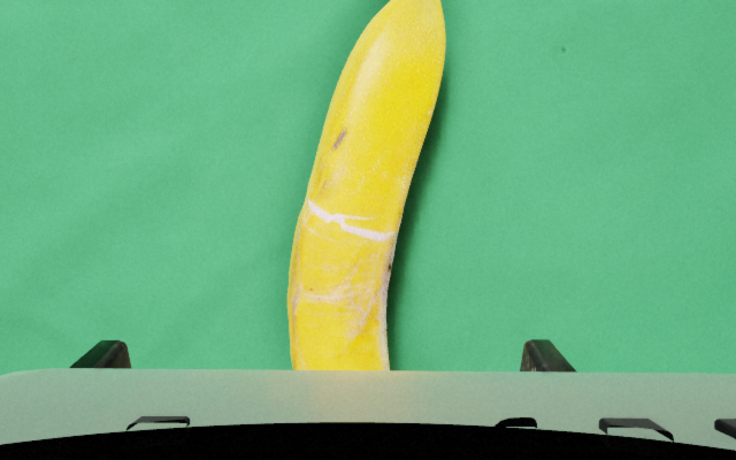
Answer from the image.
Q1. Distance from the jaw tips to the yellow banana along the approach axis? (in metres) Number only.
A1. 0.062

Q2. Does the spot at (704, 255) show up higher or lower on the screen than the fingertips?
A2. higher

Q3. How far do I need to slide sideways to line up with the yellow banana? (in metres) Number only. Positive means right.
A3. 0.006

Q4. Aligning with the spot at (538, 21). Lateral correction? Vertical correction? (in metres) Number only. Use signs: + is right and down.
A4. [0.067, -0.059]

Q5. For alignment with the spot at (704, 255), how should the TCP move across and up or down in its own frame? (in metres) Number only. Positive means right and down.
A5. [0.127, 0.015]

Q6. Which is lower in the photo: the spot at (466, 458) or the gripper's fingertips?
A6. the spot at (466, 458)

